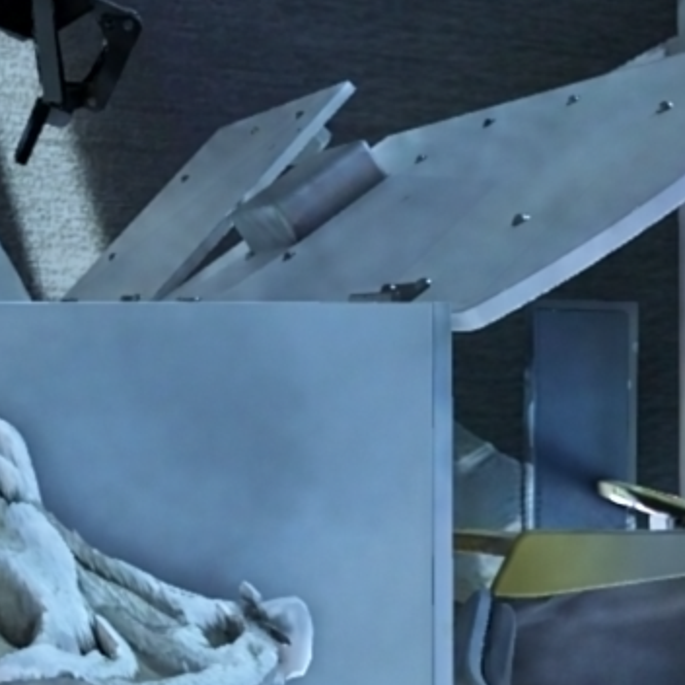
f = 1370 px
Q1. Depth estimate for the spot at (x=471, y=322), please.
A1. Looking through the camera, the spot at (x=471, y=322) is about 55.5 cm away.

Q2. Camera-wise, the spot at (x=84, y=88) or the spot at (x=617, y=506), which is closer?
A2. Of the two, the spot at (x=84, y=88) and the spot at (x=617, y=506), the one nearest the camera is the spot at (x=84, y=88).

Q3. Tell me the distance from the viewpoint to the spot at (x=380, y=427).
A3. The camera sees the spot at (x=380, y=427) at a depth of 54.6 cm.

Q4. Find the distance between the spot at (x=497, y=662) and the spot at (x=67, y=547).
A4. A string stretched from the spot at (x=497, y=662) to the spot at (x=67, y=547) would measure 117.8 cm.

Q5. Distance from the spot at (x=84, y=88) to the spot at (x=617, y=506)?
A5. The distance separating the spot at (x=617, y=506) and the spot at (x=84, y=88) is roughly 187.5 cm.

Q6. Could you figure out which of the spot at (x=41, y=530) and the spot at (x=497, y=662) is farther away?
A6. Of the spot at (x=41, y=530) and the spot at (x=497, y=662), the more distant from the viewpoint is the spot at (x=497, y=662).

